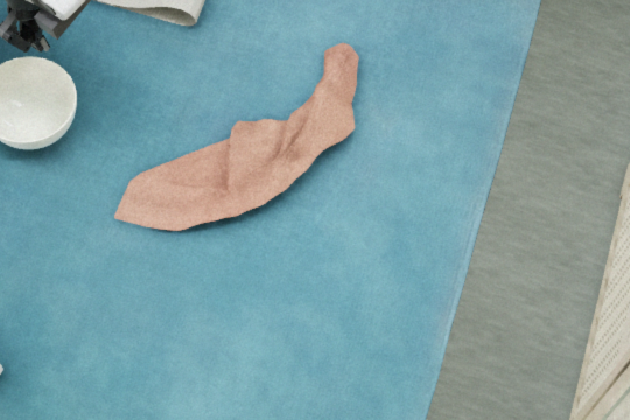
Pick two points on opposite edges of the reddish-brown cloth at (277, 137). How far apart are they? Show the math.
Physical span ≈ 31.7 cm
Edges: (145, 226), (355, 86)
Apparent span = √((355 - 145)² + (226 - 86)²) = 252 px
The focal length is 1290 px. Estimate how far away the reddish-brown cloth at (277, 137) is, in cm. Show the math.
Distance from the camera = focal length × physical span / apparent span = 1290 × 31.7 / 252 = 162.3 cm
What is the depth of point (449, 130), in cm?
163.2
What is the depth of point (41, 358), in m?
1.48
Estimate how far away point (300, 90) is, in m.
1.64
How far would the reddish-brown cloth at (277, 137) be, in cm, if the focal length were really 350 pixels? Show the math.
Distance from the camera = focal length × physical span / apparent span = 350 × 31.7 / 252 = 44.0 cm
